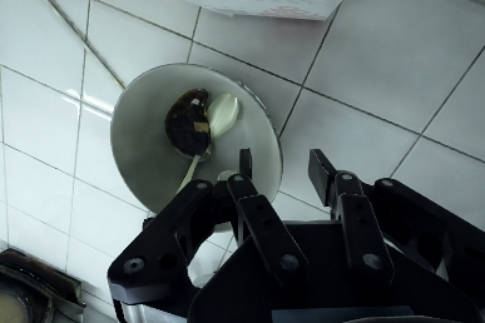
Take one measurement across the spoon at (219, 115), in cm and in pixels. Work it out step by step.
Physical span: about 3.0 cm
Endpoints: (209, 105), (231, 127)
Apparent span = sqrt((231 - 209)^2 + (127 - 105)^2) = 31 px
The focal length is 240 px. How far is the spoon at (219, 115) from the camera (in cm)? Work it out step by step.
Distance from the camera = focal length * physical span / apparent span = 240 * 3.0 / 31 = 23.2 cm
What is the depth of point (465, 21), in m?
0.18
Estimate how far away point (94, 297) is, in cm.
40.4
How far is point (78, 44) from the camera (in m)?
0.26
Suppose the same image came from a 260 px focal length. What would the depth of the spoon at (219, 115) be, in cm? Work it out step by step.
Distance from the camera = focal length * physical span / apparent span = 260 * 3.0 / 31 = 25.2 cm
